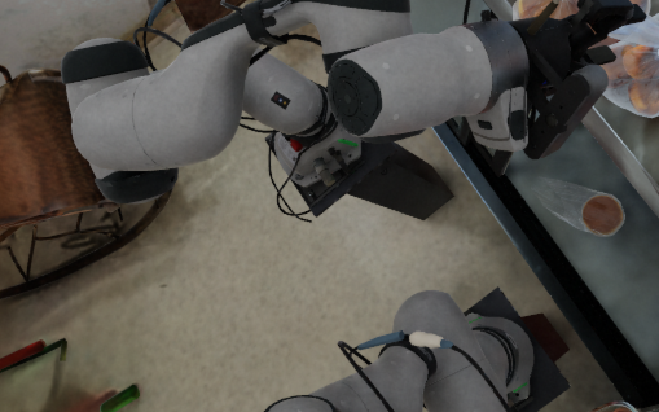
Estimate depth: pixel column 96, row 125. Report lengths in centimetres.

77.2

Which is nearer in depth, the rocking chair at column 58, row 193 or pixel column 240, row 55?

pixel column 240, row 55

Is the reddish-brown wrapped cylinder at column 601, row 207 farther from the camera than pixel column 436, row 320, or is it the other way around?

reddish-brown wrapped cylinder at column 601, row 207

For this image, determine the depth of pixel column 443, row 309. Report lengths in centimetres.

96.4

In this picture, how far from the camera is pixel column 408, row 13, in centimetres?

65.9

